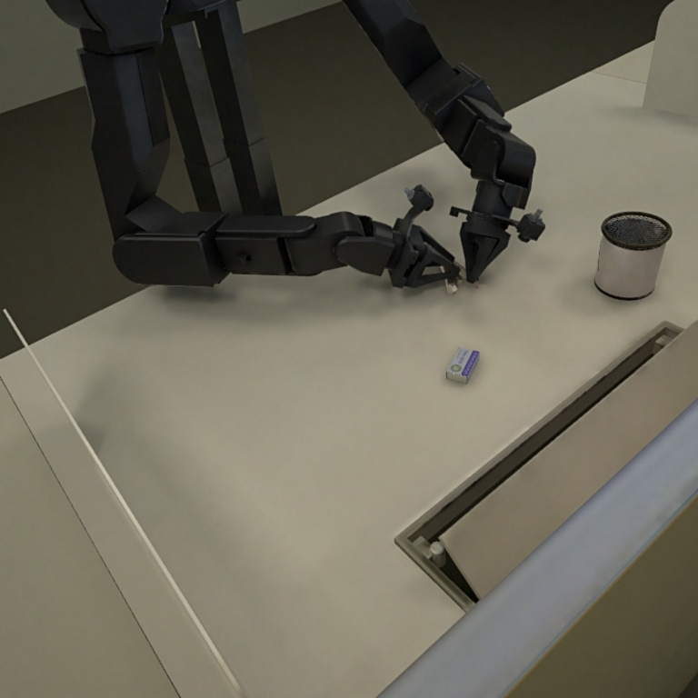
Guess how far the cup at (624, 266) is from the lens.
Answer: 87.3 cm or so.
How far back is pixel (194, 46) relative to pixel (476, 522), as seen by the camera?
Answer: Around 40.0 cm, I think.
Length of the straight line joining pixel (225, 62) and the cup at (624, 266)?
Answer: That's roughly 72.6 cm.
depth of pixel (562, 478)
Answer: About 65.7 cm.
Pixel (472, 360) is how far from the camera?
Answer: That's 83.1 cm.
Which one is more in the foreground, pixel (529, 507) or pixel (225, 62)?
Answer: That's pixel (529, 507).
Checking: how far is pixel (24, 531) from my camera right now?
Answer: 72.7 cm from the camera.
